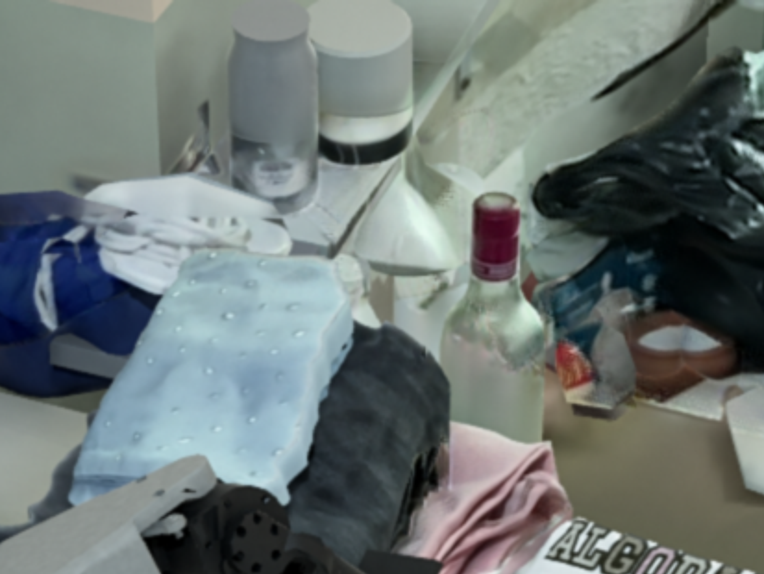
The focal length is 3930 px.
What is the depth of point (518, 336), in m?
2.991
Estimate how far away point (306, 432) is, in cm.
232.7
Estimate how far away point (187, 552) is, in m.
2.129
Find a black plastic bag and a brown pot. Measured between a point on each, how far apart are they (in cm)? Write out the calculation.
Black plastic bag: at (735, 208), depth ≈ 314.3 cm
Brown pot: at (716, 369), depth ≈ 326.1 cm
Difference in the image plane ≈ 12.2 cm
Depth difference = 326.1 - 314.3 = 11.8 cm
Straight-line distance = sqrt(difference in the image plane^2 + depth difference^2) = sqrt(12.2^2 + 11.8^2) = 17.0 cm
